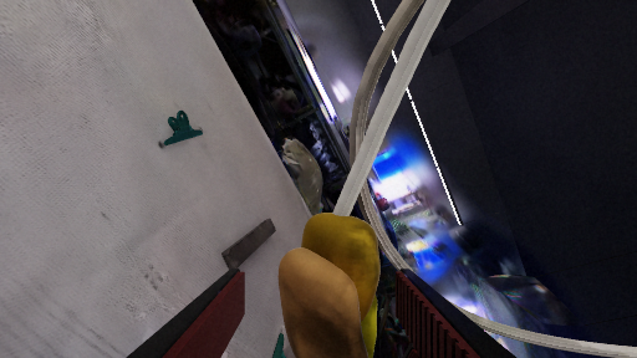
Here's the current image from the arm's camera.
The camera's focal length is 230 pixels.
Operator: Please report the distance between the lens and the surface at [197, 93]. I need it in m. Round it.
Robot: 0.70 meters
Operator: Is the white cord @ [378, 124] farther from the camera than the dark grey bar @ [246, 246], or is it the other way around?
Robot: the dark grey bar
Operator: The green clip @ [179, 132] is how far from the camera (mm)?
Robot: 549 millimeters
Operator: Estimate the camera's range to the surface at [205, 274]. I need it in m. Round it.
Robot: 0.47 meters
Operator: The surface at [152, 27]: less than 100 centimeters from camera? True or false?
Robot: true
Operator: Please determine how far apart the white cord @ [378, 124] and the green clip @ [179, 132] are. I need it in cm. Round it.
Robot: 58 centimeters
